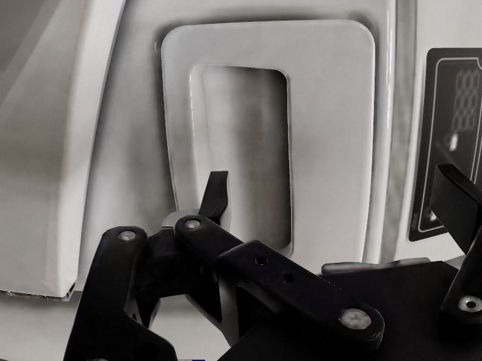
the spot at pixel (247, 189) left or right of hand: left
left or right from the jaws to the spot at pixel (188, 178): left
